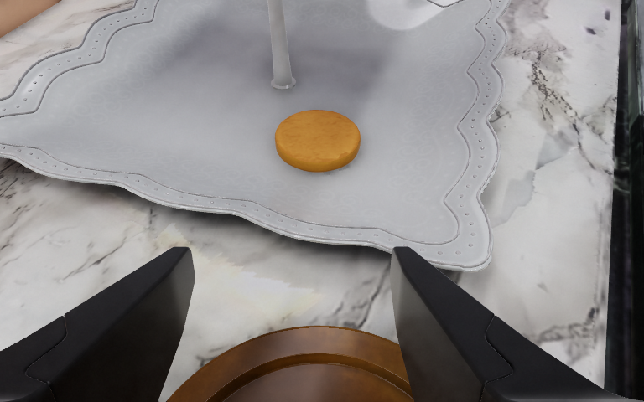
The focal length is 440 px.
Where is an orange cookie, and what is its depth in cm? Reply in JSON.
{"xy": [328, 141], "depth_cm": 21.7}
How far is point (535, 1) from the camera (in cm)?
35.3
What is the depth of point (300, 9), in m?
0.323
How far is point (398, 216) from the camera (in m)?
0.184
